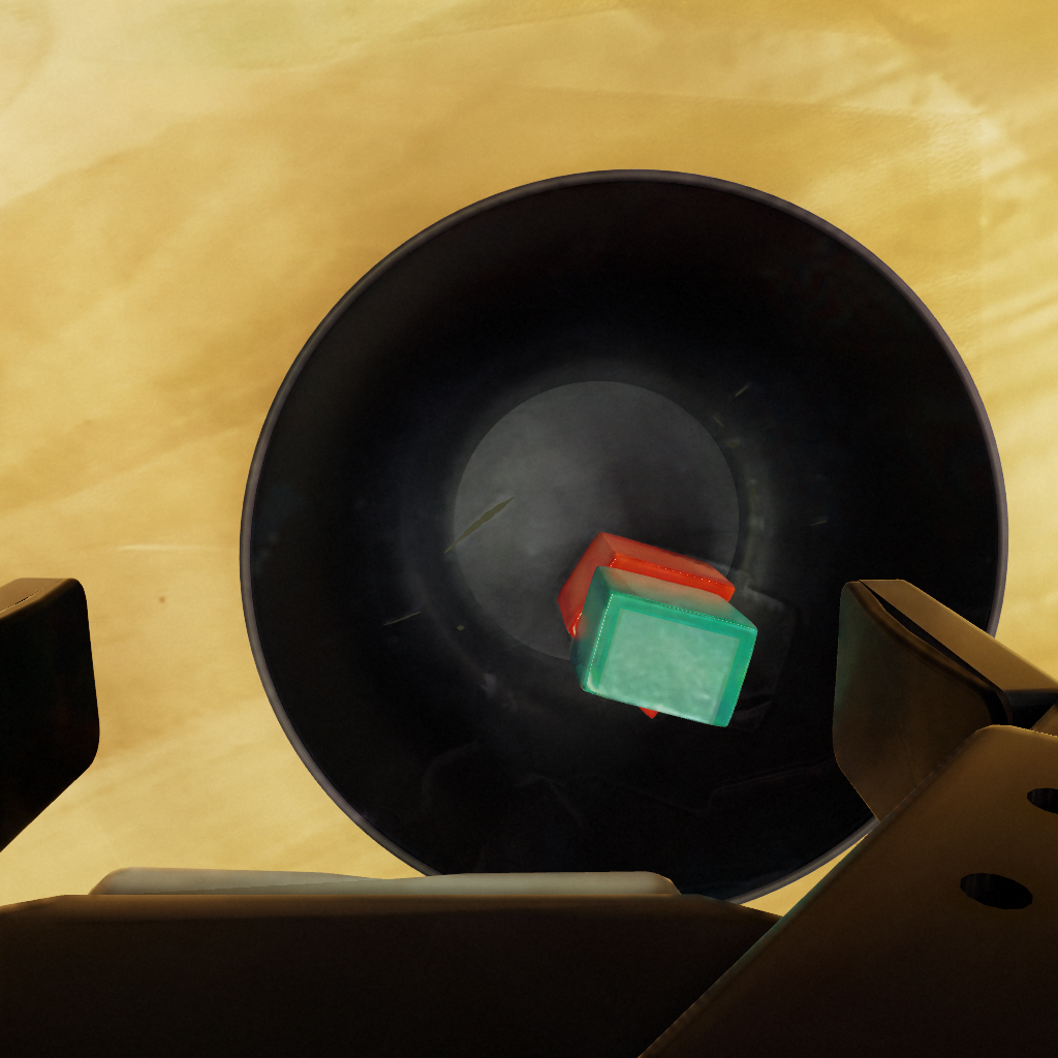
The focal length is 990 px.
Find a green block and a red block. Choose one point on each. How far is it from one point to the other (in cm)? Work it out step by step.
Green block: pixel (657, 655), depth ≈ 21.1 cm
Red block: pixel (685, 566), depth ≈ 25.5 cm
Gap in the image plane ≈ 2.2 cm
Depth gap = 25.5 - 21.1 = 4.4 cm
Distance = √(gap in the image plane² + depth gap²) = √(2.2² + 4.4²) = 4.9 cm
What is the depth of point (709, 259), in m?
0.242
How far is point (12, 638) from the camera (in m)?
0.094
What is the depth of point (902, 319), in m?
0.219
